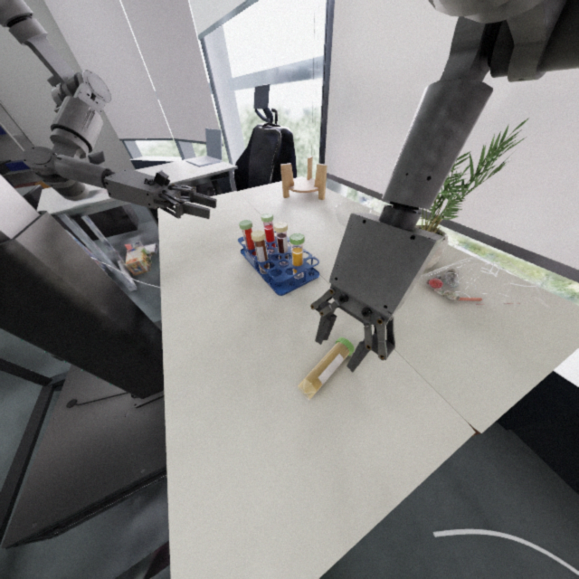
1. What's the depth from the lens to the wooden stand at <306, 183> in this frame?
Maybe 36.1 inches.
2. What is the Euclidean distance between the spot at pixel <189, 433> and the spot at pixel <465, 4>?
My estimate is 17.4 inches.
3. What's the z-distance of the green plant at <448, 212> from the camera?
Close to 16.1 inches.
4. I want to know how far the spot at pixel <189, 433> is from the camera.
I'd estimate 11.4 inches.
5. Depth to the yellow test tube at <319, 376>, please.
The camera is 12.1 inches from the yellow test tube at <319, 376>.
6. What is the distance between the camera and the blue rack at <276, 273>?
About 20.9 inches from the camera.
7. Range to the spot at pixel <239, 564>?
Depth: 8.1 inches.
